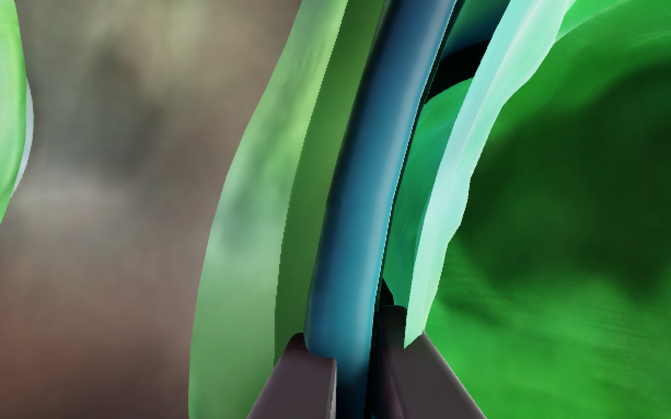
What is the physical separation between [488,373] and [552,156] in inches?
3.41

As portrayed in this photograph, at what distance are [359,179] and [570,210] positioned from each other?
0.967 feet

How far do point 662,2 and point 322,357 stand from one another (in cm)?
21.6

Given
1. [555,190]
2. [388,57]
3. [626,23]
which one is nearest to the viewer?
[388,57]

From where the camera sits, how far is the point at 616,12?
297 mm

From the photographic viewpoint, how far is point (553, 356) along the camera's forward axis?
1.196 feet

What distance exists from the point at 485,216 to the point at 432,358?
0.932 feet

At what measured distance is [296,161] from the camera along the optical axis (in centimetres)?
9.6

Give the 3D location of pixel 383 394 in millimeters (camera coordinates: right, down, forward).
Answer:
(5, 20, 106)

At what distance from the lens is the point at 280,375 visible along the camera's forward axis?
0.093 m

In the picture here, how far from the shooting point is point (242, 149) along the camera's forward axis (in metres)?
0.103

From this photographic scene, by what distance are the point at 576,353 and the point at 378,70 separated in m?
0.289

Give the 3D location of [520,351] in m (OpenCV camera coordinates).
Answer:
(0.067, 0.051, 0.362)

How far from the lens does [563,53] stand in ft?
1.132

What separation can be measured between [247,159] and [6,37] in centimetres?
32.9

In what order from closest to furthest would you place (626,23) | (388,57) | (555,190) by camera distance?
(388,57), (626,23), (555,190)

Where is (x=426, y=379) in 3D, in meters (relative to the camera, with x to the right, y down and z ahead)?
(0.008, 0.016, 0.092)

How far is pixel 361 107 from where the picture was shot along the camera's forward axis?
0.098 m

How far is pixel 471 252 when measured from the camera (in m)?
0.372

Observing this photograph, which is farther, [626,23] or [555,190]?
[555,190]

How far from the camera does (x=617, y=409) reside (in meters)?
0.359

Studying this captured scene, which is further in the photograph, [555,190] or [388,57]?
[555,190]
